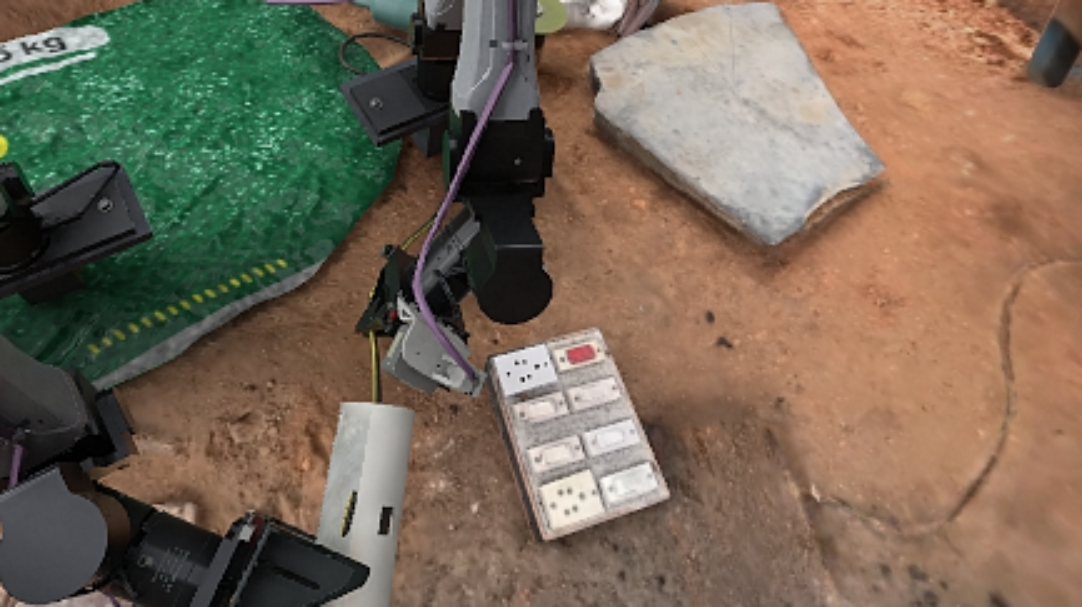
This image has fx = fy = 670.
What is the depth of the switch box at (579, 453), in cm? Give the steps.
Actual span ≈ 19.0 cm
Endpoints: (542, 339), (602, 521)
Span in pixels = √((602 - 542)² + (521 - 339)²) = 192 px
Depth = focal length · actual span / span in pixels = 670 · 19.0 / 192 = 66.3 cm
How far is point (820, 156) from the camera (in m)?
0.945
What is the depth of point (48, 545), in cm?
38.3
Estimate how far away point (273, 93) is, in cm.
92.1
